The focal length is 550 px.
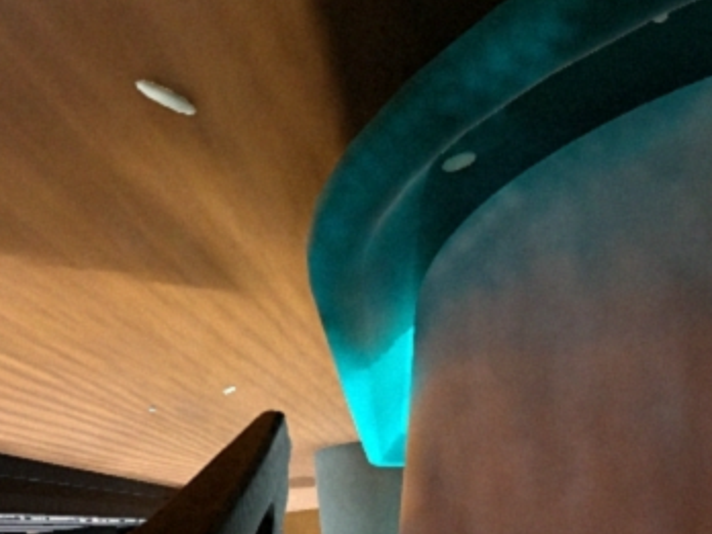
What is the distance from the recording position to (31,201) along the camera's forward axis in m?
0.079

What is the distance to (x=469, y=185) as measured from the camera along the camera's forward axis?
0.076 meters

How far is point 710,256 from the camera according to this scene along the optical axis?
0.141 ft

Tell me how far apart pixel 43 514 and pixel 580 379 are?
0.943 feet

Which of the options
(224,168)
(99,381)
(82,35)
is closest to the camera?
(82,35)

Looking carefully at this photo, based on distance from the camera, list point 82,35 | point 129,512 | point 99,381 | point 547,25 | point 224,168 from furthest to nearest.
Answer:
1. point 129,512
2. point 99,381
3. point 224,168
4. point 82,35
5. point 547,25

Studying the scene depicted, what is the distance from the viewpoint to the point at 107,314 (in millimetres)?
118

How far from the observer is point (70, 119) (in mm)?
65

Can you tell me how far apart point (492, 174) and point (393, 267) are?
0.065 ft

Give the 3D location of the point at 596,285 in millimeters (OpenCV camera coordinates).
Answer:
(22, 2, 49)

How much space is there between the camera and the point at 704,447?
0.038 meters

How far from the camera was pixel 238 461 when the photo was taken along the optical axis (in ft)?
0.260

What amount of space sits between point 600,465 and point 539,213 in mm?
26

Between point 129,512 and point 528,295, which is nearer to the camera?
point 528,295

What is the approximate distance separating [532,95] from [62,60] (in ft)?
0.165

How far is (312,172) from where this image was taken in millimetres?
79

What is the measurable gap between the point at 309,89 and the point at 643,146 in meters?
0.037

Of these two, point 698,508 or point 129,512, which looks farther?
point 129,512

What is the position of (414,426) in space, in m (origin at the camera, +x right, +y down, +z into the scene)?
(0.008, 0.021, 0.073)

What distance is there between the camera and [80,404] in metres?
0.181

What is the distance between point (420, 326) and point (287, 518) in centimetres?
102.2

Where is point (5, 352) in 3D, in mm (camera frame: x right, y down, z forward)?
(-82, 20, 132)

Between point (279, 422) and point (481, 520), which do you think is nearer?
point (481, 520)
